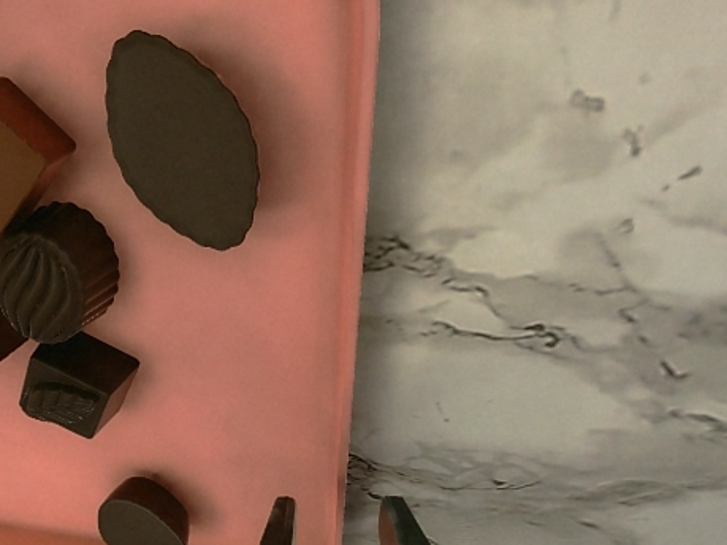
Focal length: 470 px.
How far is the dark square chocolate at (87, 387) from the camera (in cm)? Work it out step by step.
True size ≈ 3.1 cm
Endpoints: (28, 361), (121, 403)
Size in pixels = √((121 − 28)² + (403 − 361)²) = 102 px
Distance from the camera = focal length × true size / size in pixels = 470 × 3.1 / 102 = 14.3 cm
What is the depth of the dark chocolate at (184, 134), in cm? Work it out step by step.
True size ≈ 2.8 cm
Endpoints: (134, 191), (230, 85)
Size in pixels = √((230 − 134)² + (191 − 85)²) = 143 px
Distance from the camera = focal length × true size / size in pixels = 470 × 2.8 / 143 = 9.2 cm
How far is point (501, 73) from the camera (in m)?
0.090
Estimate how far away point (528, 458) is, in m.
0.144
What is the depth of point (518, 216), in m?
0.104
